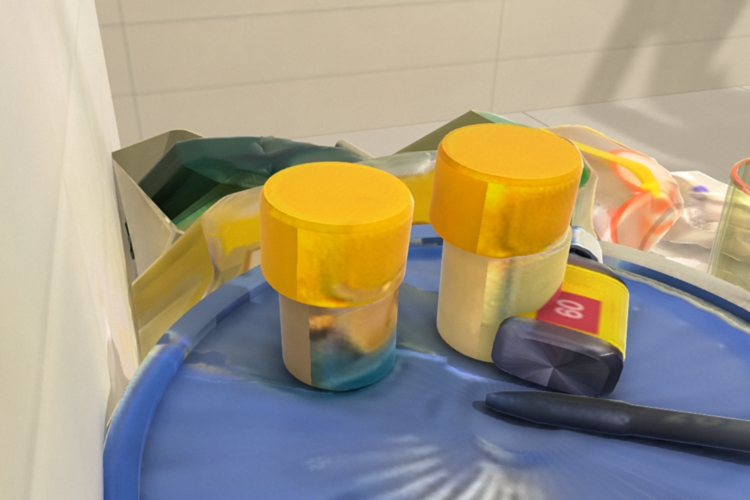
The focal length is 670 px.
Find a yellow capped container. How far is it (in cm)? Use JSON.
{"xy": [496, 299], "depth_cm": 20.1}
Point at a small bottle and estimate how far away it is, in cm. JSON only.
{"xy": [583, 351], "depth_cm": 19.3}
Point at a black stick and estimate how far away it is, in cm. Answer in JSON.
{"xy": [628, 416], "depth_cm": 18.3}
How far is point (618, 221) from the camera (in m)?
0.524
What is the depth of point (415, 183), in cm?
36.9
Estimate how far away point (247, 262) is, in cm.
37.5
